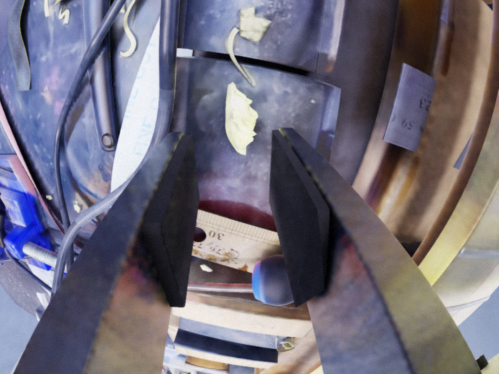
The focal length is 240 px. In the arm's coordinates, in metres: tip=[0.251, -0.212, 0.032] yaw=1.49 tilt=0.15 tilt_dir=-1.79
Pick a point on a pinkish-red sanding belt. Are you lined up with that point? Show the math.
Pinkish-red sanding belt: at (1, 116)
Spot straight below the gripper: (236, 150)
Gap right in the picture ≈ -0.208 m
Gap up in the picture ≈ 0.024 m
Picture right, in the arm's axes = (cos(yaw), sin(yaw)) = (cos(1.49), sin(1.49)) = (0.081, 0.997)
Picture up, in the arm's axes = (-sin(yaw), cos(yaw)) = (-0.997, 0.081)
Move = gap right × picture right + gap up × picture up = -0.208 × (0.081, 0.997) + 0.024 × (-0.997, 0.081) = (-0.041, -0.205) m
Target = tip + move = (0.251, -0.212) + (-0.041, -0.205) = (0.210, -0.417) m
Distance to move = √((-0.041)² + (-0.205)²) = 0.209 m
Lined up (within 0.02 m)? 0.209 ≥ 0.02, so no
